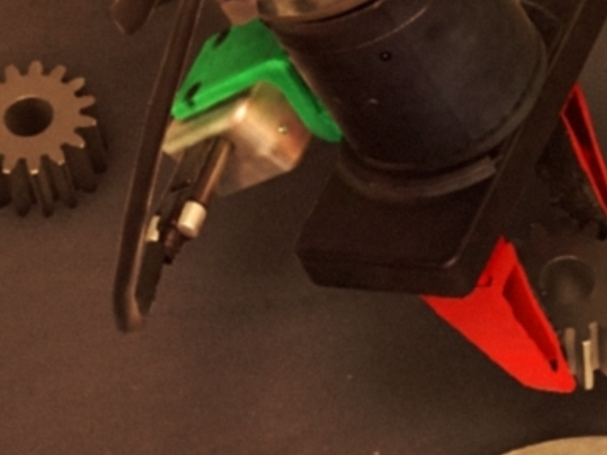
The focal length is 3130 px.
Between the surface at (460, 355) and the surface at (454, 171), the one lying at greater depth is the surface at (460, 355).
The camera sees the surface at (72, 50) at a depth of 1.006 meters.
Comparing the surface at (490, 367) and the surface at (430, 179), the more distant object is the surface at (490, 367).
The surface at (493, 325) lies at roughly 0.832 meters from the camera.
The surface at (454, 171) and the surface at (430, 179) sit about 0.007 meters from each other.
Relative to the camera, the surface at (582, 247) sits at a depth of 0.872 meters.
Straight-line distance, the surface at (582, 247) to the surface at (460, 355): 0.072 meters.
